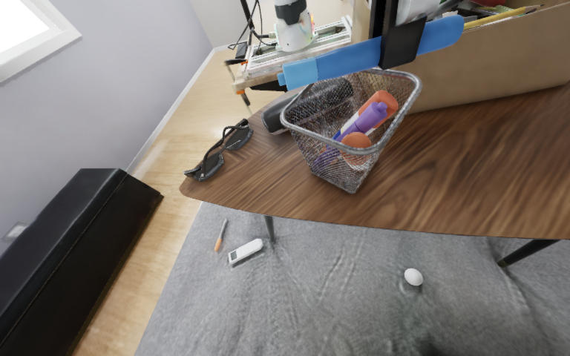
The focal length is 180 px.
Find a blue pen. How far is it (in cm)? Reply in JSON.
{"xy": [348, 65], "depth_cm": 12.0}
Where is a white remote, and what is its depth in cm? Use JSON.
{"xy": [251, 248], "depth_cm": 68.0}
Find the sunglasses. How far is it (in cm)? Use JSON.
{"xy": [198, 173], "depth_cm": 30.4}
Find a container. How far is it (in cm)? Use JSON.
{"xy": [315, 136], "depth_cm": 14.7}
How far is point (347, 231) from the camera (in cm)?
63.4
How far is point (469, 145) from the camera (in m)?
0.22
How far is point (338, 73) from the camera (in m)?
0.12
